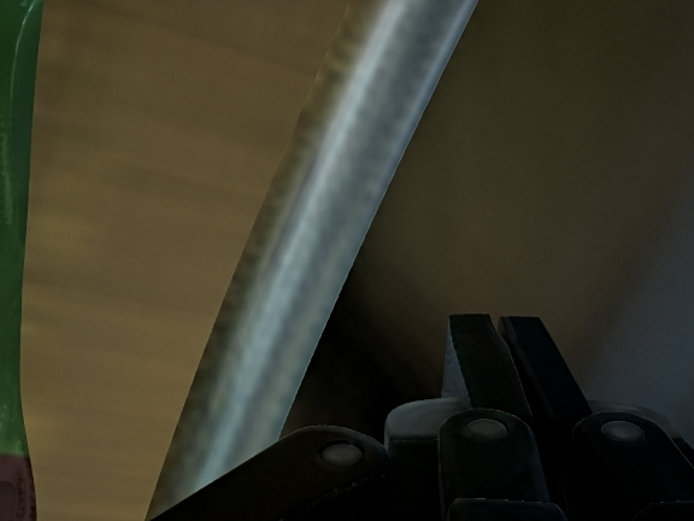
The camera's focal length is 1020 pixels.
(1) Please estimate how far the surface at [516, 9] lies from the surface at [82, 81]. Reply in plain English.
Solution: About 72.1cm apart.
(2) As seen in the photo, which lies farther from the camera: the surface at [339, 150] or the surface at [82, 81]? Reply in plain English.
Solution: Looks like the surface at [82, 81].
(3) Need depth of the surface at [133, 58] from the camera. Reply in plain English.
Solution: I'd estimate 93.5cm.
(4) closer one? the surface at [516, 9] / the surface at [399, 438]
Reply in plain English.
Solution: The surface at [399, 438], I think.
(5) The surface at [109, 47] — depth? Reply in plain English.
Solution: Close to 92.3cm.
